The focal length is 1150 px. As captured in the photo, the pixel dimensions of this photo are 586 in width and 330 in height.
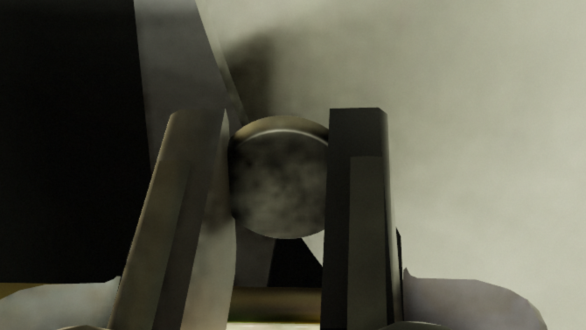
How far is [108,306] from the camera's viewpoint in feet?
0.34

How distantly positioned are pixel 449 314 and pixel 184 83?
4.254ft

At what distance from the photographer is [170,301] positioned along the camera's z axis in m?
0.10

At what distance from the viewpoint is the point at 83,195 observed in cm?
147.4

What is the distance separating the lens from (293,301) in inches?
21.05

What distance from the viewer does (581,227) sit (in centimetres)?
21.6

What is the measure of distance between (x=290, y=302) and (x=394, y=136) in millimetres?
367

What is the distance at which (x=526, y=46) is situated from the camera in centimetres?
18.7

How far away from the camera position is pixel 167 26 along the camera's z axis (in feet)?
4.42

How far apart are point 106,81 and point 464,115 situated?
1232mm

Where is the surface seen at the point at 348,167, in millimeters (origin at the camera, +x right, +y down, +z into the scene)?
(5, 0, 114)

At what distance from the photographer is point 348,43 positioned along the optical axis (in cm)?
15.7

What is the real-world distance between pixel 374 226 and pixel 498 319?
0.01 metres

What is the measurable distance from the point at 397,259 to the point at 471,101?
0.273 feet

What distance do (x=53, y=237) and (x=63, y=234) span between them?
0.01m

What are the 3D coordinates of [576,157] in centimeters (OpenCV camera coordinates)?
(5.2, -0.1, 20.7)

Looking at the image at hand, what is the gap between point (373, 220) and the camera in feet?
0.35

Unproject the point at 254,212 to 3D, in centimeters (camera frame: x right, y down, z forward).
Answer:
(-0.4, 0.5, 13.1)
